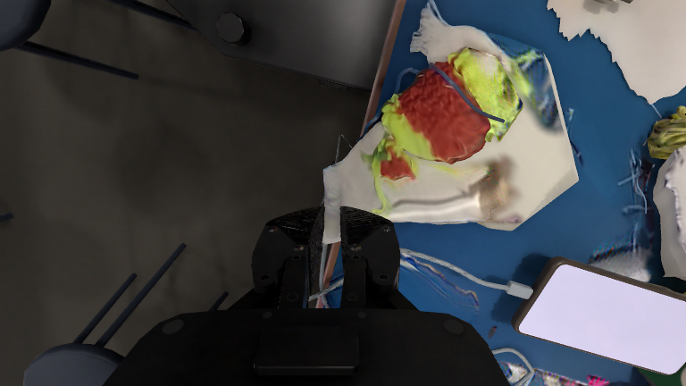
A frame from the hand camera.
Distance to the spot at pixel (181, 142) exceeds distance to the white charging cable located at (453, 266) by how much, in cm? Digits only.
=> 74.4
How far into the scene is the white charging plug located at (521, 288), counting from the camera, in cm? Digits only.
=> 23.4
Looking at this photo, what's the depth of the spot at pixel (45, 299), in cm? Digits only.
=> 118.3
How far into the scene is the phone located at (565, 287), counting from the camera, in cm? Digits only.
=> 23.2
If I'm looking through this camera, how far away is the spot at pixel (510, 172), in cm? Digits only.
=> 23.3
